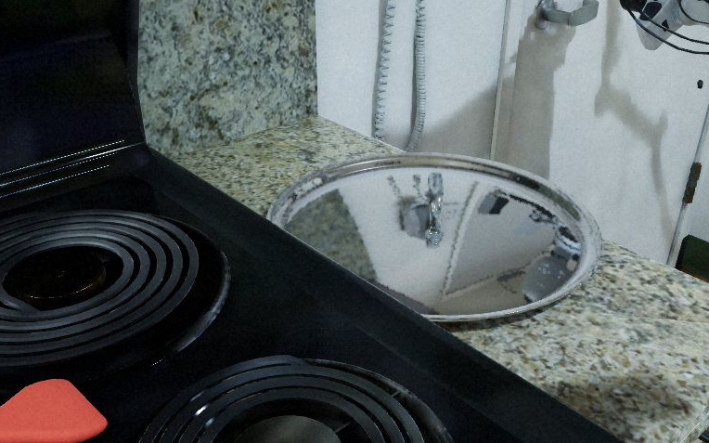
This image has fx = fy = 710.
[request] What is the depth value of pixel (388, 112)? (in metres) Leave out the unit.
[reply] 1.075
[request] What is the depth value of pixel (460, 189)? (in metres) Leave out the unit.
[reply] 0.722
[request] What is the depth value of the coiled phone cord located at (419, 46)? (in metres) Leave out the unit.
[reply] 1.052
